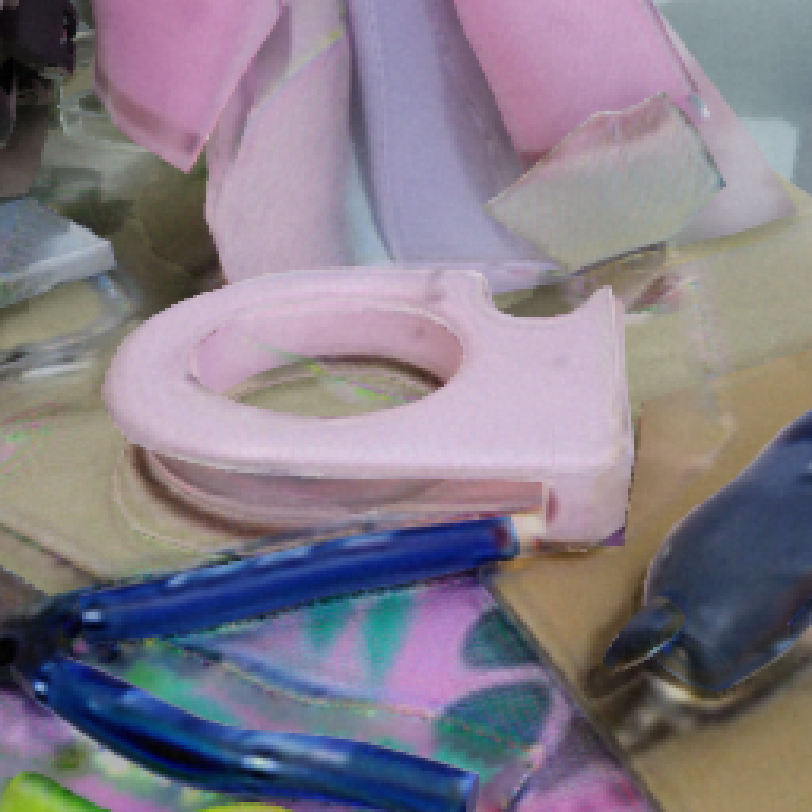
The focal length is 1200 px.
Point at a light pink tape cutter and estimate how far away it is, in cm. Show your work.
Pixel: (524, 432)
Opposite edges: (107, 412), (631, 412)
Size in pixels = 631 - 107 = 524 px
True size ~ 12.7 cm
Depth = focal length * true size / size in pixels = 1200 * 12.7 / 524 = 29.1 cm
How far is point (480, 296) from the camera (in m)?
0.339
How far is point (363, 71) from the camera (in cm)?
35.2
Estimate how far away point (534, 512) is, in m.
0.297
